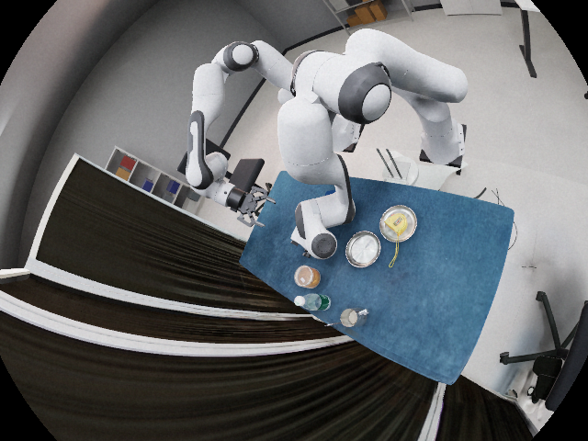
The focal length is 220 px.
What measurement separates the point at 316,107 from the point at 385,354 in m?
0.710

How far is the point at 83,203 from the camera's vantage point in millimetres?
630

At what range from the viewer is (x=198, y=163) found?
2.087ft

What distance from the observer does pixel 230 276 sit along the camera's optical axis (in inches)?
45.03

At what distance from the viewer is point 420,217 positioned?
2.265 feet

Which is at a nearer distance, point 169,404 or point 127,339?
point 169,404

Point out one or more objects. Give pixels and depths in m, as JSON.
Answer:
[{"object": "metal plate", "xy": [369, 246], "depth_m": 0.776}, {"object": "silver metal pouring kettle", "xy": [349, 316], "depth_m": 0.722}, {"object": "clear water bottle", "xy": [315, 302], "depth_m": 0.711}, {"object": "yellow wedge", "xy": [399, 226], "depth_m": 0.697}]

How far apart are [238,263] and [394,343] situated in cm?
93.9

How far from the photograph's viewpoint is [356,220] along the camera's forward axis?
85.7cm

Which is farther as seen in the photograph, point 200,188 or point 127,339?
point 200,188

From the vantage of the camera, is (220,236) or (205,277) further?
(220,236)

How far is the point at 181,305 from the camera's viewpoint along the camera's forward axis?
2.752 ft

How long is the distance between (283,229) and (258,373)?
2.448 feet

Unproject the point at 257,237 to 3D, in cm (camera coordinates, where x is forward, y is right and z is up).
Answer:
(119.9, -19.7, -9.2)

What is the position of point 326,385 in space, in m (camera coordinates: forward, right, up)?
(0.445, 0.081, -0.410)

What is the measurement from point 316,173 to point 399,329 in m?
0.552

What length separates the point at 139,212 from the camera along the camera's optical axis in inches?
33.91

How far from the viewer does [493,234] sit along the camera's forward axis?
498mm
